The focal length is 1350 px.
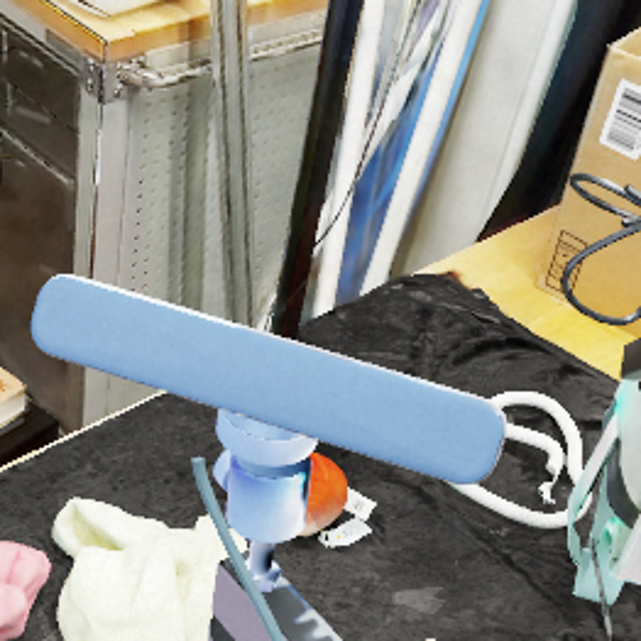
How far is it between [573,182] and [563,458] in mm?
544

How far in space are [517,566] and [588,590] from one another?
92 millimetres

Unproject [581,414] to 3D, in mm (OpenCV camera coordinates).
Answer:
(281, 105, 1495)

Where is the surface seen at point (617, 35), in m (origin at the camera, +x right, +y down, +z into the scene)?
(0.401, -0.383, 1.953)

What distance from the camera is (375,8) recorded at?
222.1 cm

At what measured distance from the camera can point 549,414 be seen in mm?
1489

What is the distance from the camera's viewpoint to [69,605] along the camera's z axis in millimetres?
1104

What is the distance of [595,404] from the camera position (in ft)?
4.971

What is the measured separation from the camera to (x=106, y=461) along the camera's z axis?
4.293ft

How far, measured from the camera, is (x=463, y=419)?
46.2cm

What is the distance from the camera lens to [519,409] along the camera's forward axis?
148.9cm

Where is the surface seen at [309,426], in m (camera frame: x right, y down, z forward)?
(-0.004, 0.037, 0.470)

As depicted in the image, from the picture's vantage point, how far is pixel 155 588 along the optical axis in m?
1.084

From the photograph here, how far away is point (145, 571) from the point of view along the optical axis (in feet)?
3.581
